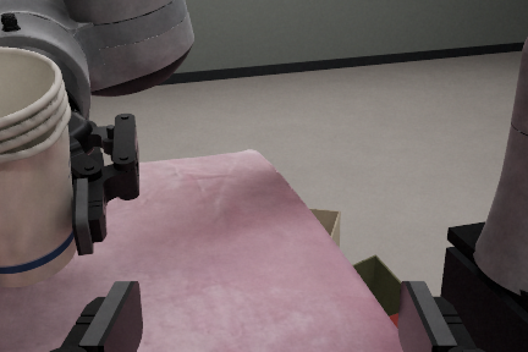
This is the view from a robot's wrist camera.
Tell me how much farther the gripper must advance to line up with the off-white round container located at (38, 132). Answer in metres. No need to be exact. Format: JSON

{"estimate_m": 0.05}

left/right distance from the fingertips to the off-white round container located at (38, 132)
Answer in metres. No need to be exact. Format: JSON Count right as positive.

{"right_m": -0.10}

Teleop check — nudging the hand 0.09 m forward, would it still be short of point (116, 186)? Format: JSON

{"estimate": true}

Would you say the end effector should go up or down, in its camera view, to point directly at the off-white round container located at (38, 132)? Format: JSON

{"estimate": "up"}

